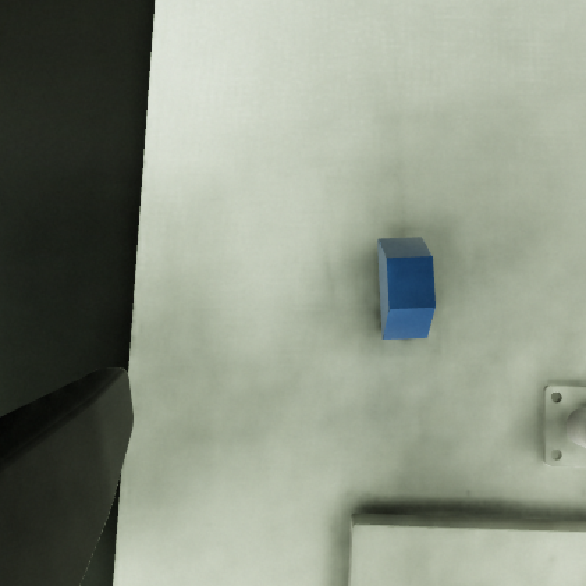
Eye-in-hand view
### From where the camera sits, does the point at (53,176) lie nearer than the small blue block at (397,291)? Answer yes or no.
No

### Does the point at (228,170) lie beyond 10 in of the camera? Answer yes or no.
No

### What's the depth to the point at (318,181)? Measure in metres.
Somewhere near 0.158 m.

